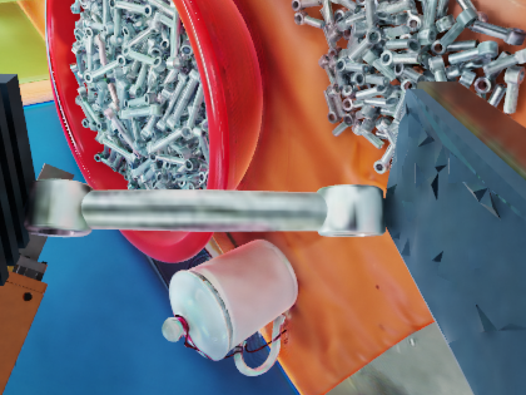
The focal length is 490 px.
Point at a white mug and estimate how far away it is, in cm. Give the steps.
Position in the image: (257, 268)
Endpoints: (231, 250), (279, 347)
Size in pixels = √((279 − 231)² + (347 − 250)²) = 108 px
Actual size ≈ 10.7 cm
Depth = focal length × actual size ÷ size in pixels = 490 × 10.7 ÷ 108 = 48.5 cm
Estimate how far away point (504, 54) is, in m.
0.281
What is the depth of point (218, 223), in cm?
7.4
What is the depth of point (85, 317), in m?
0.526
